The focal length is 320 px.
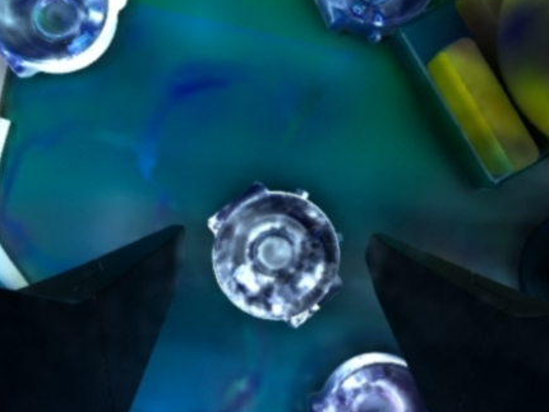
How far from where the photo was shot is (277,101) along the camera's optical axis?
0.417 feet

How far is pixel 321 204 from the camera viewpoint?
5.01 inches

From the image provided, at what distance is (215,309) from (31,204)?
0.080 m

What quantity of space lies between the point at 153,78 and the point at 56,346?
0.106 m

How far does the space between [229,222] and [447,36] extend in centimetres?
10.5

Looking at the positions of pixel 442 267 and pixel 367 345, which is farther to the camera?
pixel 367 345

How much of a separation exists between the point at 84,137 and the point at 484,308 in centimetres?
13.5

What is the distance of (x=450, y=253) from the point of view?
130 millimetres

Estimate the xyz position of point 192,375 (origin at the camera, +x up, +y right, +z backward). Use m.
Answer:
(-0.064, -0.031, -0.122)

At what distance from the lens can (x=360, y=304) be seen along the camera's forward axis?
0.127 metres

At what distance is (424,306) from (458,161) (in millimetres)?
72

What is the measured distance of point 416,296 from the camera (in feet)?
0.270

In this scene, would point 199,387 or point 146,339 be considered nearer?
point 146,339

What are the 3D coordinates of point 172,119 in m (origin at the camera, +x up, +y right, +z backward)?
(0.034, -0.040, -0.124)

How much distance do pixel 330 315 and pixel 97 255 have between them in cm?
9.2

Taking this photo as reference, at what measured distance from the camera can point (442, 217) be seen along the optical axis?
0.131 meters

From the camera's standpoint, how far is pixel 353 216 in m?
0.128

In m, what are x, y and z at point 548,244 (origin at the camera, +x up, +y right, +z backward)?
(-0.015, 0.106, -0.129)

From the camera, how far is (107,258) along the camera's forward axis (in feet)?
0.237

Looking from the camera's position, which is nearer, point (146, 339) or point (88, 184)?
point (146, 339)

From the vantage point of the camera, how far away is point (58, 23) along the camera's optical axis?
4.64 inches
